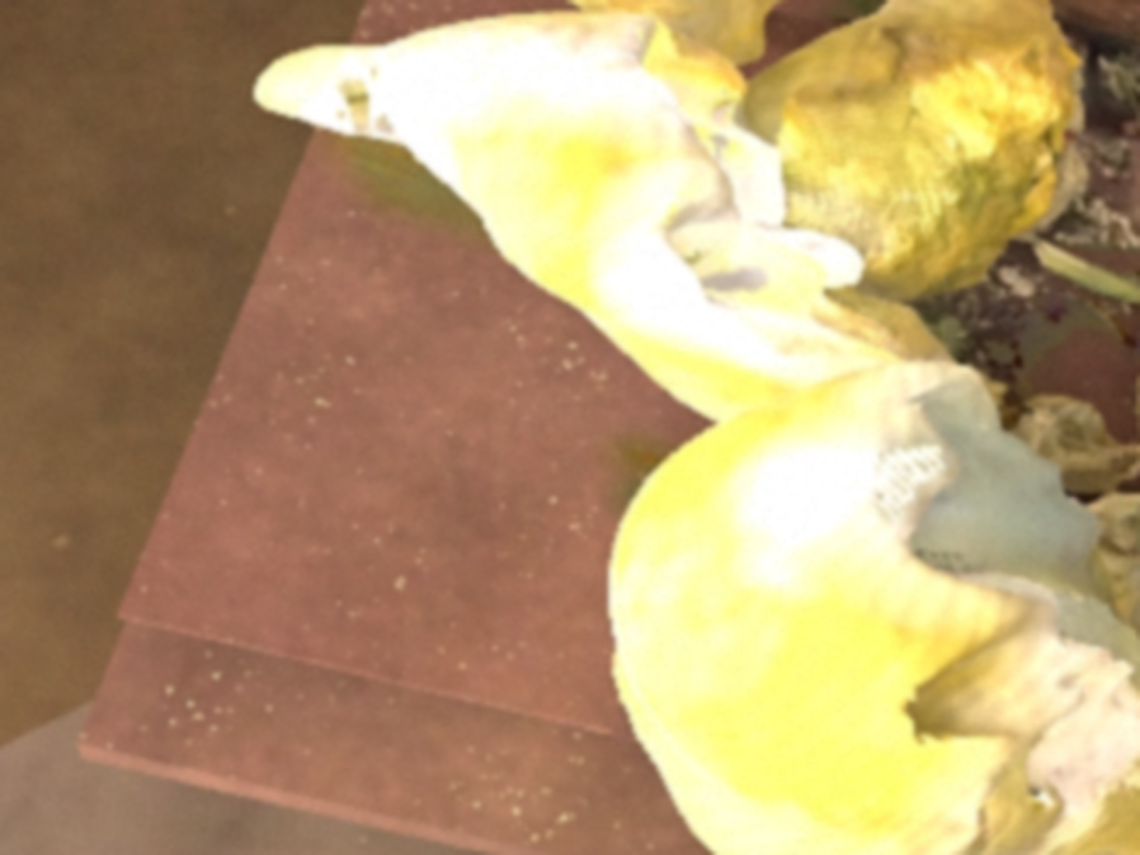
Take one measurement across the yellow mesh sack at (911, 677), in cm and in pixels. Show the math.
Physical size: about 43.2 cm
Edge pixels: (681, 812), (1104, 565)
Size in pixels = sqrt((1104 - 681)^2 + (812 - 565)^2) = 490 px
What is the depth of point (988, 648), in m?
1.547
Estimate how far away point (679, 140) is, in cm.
169.9
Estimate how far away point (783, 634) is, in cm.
154.4
